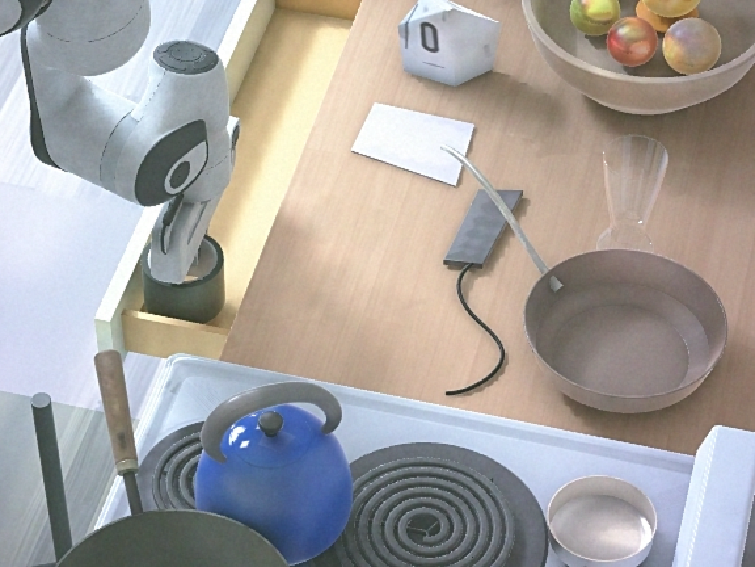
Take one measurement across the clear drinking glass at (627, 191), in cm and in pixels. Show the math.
True size ≈ 5.5 cm
Opposite edges: (605, 190), (657, 194)
Size in pixels = sqrt((657 - 605)^2 + (194 - 190)^2) = 52 px
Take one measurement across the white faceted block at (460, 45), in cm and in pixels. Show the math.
True size ≈ 12.4 cm
Opposite edges: (398, 27), (495, 56)
Size in pixels = sqrt((495 - 398)^2 + (56 - 27)^2) = 101 px
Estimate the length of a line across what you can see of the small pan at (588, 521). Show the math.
True size ≈ 10.4 cm
Opposite edges: (547, 521), (656, 521)
Size in pixels = 656 - 547 = 109 px
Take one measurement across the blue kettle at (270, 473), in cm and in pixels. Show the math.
True size ≈ 14.7 cm
Opposite edges: (196, 473), (350, 473)
Size in pixels = 350 - 196 = 154 px
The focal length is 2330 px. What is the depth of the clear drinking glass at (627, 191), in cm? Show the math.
Depth = focal length * true size / size in pixels = 2330 * 5.5 / 52 = 246.4 cm
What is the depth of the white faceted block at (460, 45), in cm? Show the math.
Depth = focal length * true size / size in pixels = 2330 * 12.4 / 101 = 286.1 cm
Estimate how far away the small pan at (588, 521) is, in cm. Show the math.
Depth = focal length * true size / size in pixels = 2330 * 10.4 / 109 = 222.3 cm
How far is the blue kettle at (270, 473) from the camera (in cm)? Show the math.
Depth = focal length * true size / size in pixels = 2330 * 14.7 / 154 = 222.4 cm
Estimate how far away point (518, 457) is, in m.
2.328
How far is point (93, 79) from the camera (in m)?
4.150
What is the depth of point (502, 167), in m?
2.658
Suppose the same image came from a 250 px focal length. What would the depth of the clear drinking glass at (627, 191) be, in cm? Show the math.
Depth = focal length * true size / size in pixels = 250 * 5.5 / 52 = 26.4 cm
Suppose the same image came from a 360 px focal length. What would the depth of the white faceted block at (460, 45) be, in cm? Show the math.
Depth = focal length * true size / size in pixels = 360 * 12.4 / 101 = 44.2 cm
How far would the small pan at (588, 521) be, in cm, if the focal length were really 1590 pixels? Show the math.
Depth = focal length * true size / size in pixels = 1590 * 10.4 / 109 = 151.7 cm
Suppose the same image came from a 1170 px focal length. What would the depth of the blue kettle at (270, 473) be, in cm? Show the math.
Depth = focal length * true size / size in pixels = 1170 * 14.7 / 154 = 111.7 cm
